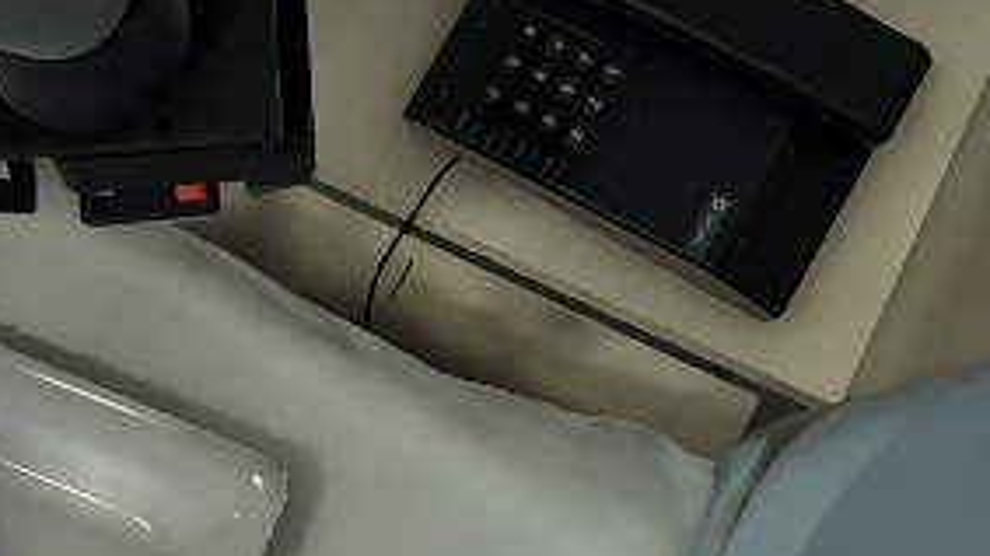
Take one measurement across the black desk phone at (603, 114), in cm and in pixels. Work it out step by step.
True size ≈ 19.6 cm
Opposite edges: (451, 30), (825, 237)
Size in pixels = sqrt((825 - 451)^2 + (237 - 30)^2) = 427 px
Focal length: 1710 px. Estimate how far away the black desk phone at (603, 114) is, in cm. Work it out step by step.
Depth = focal length * true size / size in pixels = 1710 * 19.6 / 427 = 78.5 cm
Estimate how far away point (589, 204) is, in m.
0.779
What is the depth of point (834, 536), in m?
0.444
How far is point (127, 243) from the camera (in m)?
0.648
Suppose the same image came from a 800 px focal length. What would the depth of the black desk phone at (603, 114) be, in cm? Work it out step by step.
Depth = focal length * true size / size in pixels = 800 * 19.6 / 427 = 36.7 cm
